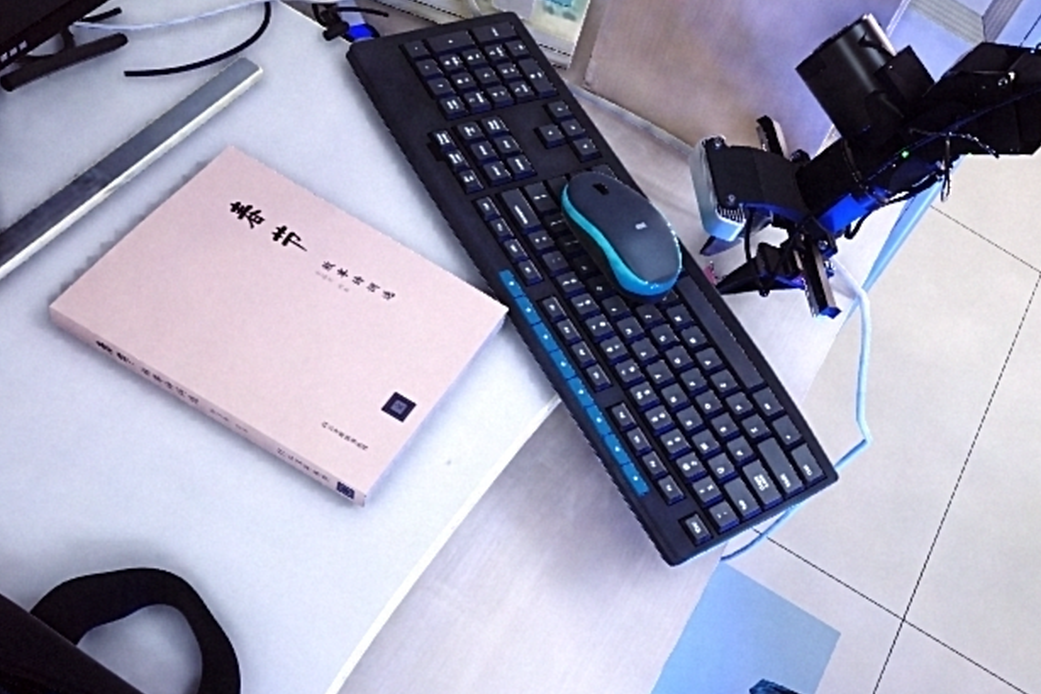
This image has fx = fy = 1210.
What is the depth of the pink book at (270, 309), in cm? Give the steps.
Physical size: about 21.4 cm
Endpoints: (134, 228), (437, 408)
Apparent size = sqrt((437 - 134)^2 + (408 - 228)^2) = 352 px
Distance = focal length * physical size / apparent size = 1210 * 21.4 / 352 = 73.6 cm
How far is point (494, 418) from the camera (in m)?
0.77
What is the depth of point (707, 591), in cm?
166.9
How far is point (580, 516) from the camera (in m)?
0.82
